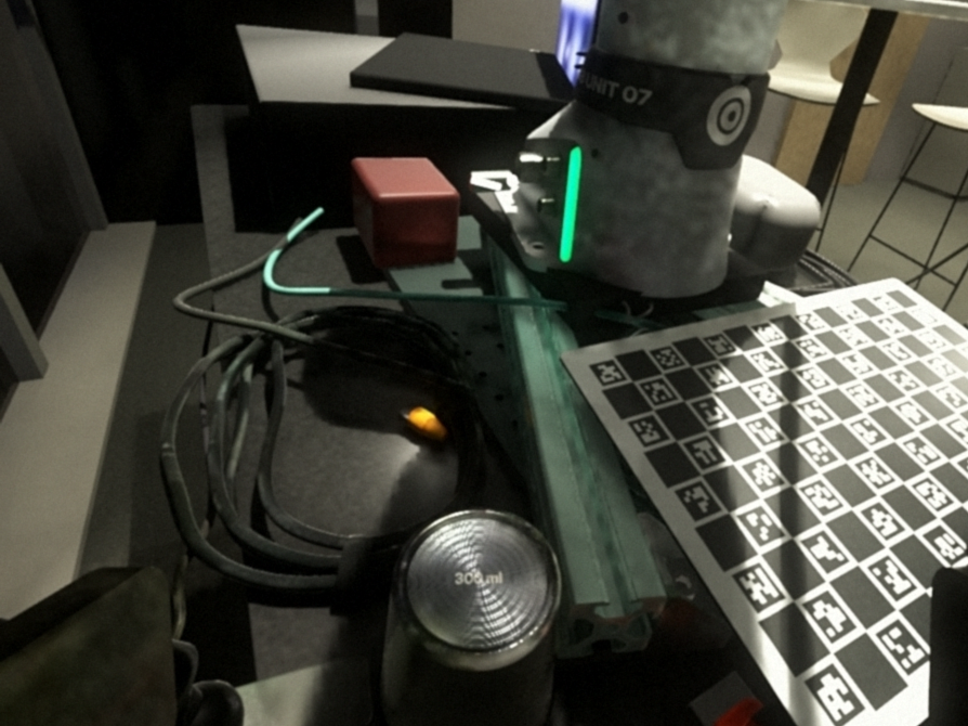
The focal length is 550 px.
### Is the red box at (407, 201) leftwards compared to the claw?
Yes.

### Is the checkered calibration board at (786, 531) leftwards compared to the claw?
No.

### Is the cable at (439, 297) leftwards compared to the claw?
Yes.

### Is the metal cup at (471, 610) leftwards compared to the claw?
Yes.

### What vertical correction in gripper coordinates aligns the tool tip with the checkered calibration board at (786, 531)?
6.5 cm down.

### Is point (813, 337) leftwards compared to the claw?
No.

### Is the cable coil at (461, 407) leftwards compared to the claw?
Yes.

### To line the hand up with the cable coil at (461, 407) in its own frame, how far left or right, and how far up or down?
5.4 cm left and 3.0 cm down.

